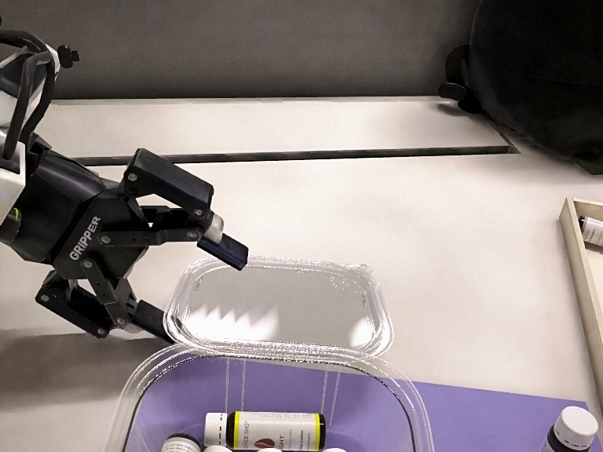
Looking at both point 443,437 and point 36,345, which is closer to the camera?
point 443,437

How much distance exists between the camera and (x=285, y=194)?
26.66 inches

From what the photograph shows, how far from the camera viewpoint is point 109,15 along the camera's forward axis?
2.539 feet

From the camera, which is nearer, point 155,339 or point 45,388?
point 45,388

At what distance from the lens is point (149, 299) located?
531mm

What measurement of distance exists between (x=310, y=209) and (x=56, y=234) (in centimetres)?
31.2

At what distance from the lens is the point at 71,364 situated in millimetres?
468

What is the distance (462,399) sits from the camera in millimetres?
467

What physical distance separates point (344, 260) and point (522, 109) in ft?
1.195

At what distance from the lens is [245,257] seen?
17.41 inches

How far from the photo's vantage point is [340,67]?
874 mm

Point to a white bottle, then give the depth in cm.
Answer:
(278,427), 40.6 cm

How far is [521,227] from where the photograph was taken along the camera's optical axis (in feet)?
2.167

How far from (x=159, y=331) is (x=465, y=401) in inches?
9.18

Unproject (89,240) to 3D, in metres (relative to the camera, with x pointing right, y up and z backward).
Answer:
(-0.143, -0.010, -0.424)

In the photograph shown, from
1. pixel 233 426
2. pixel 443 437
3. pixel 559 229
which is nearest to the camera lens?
pixel 233 426

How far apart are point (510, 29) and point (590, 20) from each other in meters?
0.093

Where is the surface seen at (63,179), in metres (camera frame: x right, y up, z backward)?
(-0.150, 0.029, -0.396)
